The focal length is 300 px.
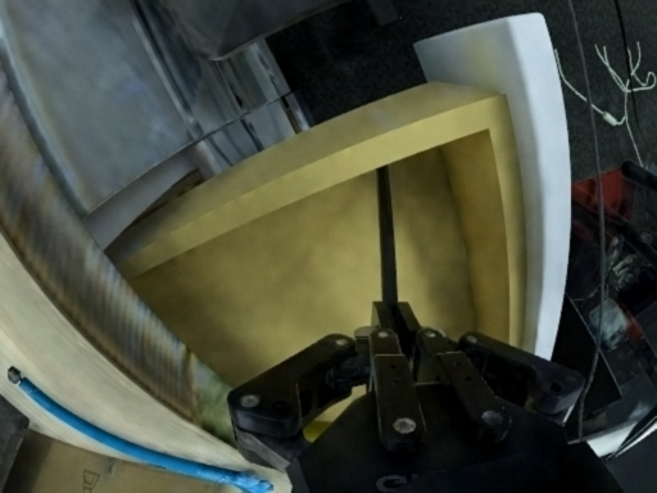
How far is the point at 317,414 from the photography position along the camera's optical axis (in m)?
0.10

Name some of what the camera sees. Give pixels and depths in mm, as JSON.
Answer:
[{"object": "large hex key", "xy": [381, 181], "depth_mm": 199}, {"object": "thin blue tube", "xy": [76, 424], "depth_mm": 154}]

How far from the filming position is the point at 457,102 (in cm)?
11.5

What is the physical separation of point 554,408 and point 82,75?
0.28 metres

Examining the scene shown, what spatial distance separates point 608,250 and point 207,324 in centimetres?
122.4

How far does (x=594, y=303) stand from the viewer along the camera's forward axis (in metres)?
1.31

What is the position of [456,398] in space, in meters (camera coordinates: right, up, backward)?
(0.039, -0.046, -0.078)

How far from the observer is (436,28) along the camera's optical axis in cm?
68.2

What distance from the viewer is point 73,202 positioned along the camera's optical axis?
112 millimetres

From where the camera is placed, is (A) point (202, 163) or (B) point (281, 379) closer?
(B) point (281, 379)

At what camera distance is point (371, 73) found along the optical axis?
774mm

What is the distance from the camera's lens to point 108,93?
5.52 inches

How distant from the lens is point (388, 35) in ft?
2.31

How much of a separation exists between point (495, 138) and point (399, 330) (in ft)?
0.34

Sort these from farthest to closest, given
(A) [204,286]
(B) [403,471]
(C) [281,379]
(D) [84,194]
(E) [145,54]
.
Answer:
(A) [204,286]
(E) [145,54]
(D) [84,194]
(C) [281,379]
(B) [403,471]

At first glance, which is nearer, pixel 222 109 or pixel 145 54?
pixel 145 54

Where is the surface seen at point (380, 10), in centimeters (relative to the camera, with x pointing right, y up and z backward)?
(13.2, 59.6, -58.9)

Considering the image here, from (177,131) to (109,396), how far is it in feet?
0.65
